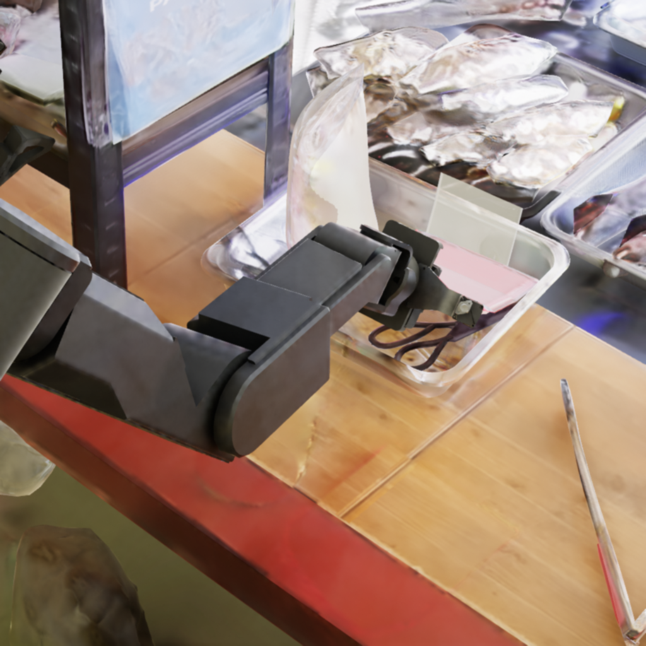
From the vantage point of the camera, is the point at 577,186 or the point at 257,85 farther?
the point at 577,186

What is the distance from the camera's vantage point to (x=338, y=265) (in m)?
1.640

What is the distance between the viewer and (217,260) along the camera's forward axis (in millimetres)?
1939

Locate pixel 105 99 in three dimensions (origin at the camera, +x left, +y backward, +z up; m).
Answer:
(0.212, -1.716, 0.219)

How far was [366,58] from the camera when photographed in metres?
2.330

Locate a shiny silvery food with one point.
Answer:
[525, 173]

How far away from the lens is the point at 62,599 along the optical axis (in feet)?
7.526

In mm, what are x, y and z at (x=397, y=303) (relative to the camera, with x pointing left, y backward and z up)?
(-75, -1787, 20)

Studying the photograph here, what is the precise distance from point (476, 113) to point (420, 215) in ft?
0.897

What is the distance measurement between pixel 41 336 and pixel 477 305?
0.660 meters

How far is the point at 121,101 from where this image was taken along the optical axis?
5.670 feet

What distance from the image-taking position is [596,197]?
2.208m

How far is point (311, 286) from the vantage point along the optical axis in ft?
5.273

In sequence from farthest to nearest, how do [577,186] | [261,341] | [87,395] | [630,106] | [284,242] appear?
[630,106], [577,186], [284,242], [261,341], [87,395]

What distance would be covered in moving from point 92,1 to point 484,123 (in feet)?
2.557

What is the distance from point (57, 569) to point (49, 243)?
124.9 cm

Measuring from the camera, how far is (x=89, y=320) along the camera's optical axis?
1.254 meters

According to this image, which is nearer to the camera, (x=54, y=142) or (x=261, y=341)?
(x=261, y=341)
